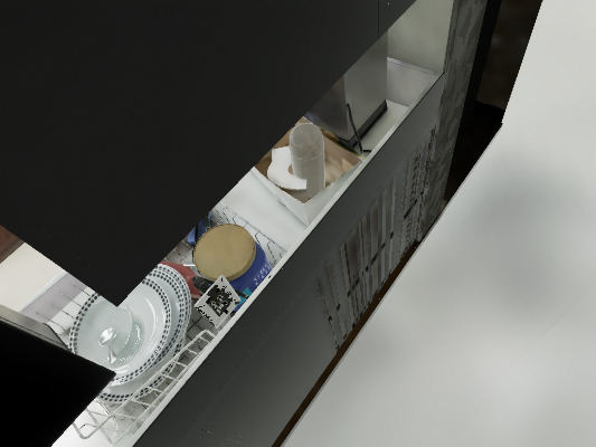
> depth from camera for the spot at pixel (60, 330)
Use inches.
42.8 in.
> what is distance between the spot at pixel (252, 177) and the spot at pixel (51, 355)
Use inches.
33.5 in.
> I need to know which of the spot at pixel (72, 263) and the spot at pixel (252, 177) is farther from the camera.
The spot at pixel (252, 177).
